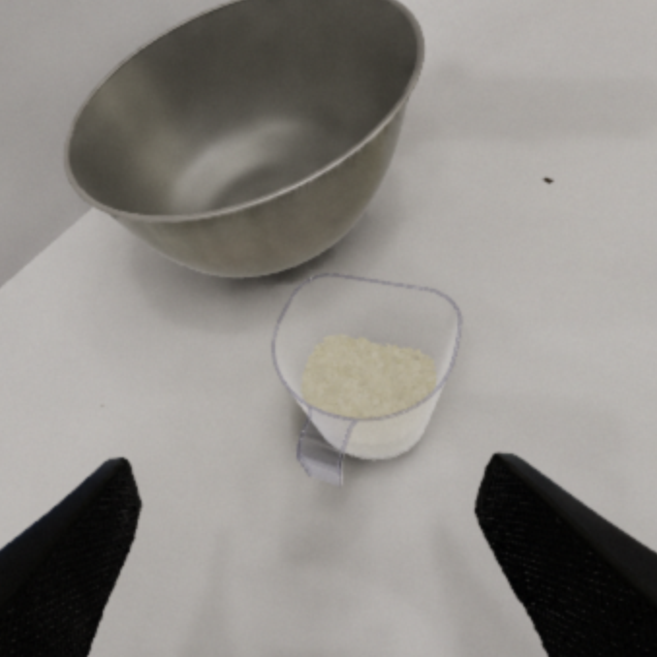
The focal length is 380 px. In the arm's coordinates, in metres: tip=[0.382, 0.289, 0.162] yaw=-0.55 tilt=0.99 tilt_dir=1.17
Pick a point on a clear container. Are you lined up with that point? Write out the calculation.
Clear container: pixel (382, 324)
Going straight down, the gripper lands at: (343, 514)
Error right in the image ≈ 0.027 m
Error up in the image ≈ 0.078 m
Image right, in the arm's axes = (cos(yaw), sin(yaw)) = (cos(-0.55), sin(-0.55)) = (0.853, -0.523)
Image up, in the arm's axes = (-sin(yaw), cos(yaw)) = (0.523, 0.853)
Move = error right × image right + error up × image up = 0.027 × (0.853, -0.523) + 0.078 × (0.523, 0.853) = (0.064, 0.052) m
Target = tip + move = (0.382, 0.289) + (0.064, 0.052) = (0.446, 0.341) m
Length of the move = √(0.064² + 0.052²) = 0.082 m
Lined up (within 0.02 m)? 0.082 ≥ 0.02, so no
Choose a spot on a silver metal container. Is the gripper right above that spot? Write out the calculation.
Silver metal container: pixel (206, 159)
Going straight down, the gripper lands at: (343, 514)
Error right in the image ≈ -0.097 m
Error up in the image ≈ 0.289 m
Image right, in the arm's axes = (cos(yaw), sin(yaw)) = (cos(-0.55), sin(-0.55)) = (0.853, -0.523)
Image up, in the arm's axes = (-sin(yaw), cos(yaw)) = (0.523, 0.853)
Move = error right × image right + error up × image up = -0.097 × (0.853, -0.523) + 0.289 × (0.523, 0.853) = (0.068, 0.297) m
Target = tip + move = (0.382, 0.289) + (0.068, 0.297) = (0.450, 0.586) m
Length of the move = √(0.068² + 0.297²) = 0.305 m
Lined up (within 0.02 m)? 0.305 ≥ 0.02, so no
